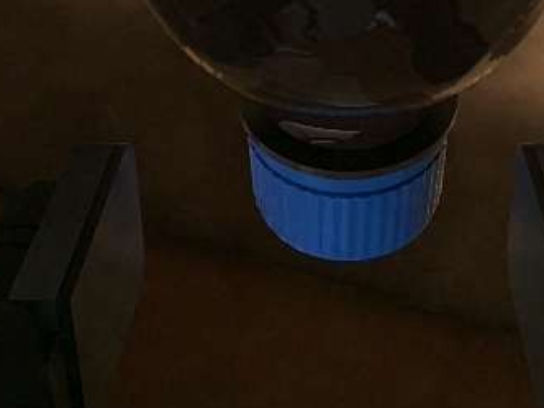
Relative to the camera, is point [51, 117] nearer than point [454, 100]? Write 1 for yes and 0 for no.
0
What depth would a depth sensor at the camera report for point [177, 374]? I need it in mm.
around 226 millimetres
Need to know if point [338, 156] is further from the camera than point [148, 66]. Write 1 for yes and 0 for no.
0
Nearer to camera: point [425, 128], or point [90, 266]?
point [90, 266]
